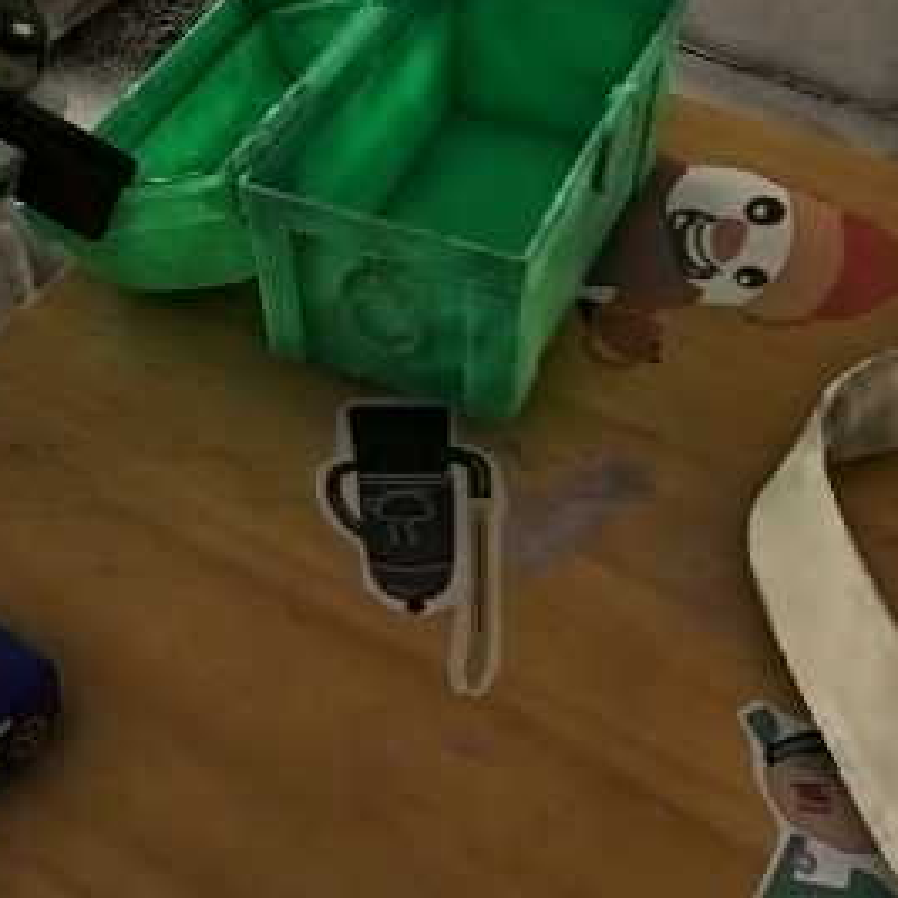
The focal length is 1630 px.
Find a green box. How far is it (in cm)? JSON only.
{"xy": [452, 200], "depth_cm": 49.0}
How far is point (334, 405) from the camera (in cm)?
43.2
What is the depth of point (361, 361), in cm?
43.4
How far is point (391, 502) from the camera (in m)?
0.405
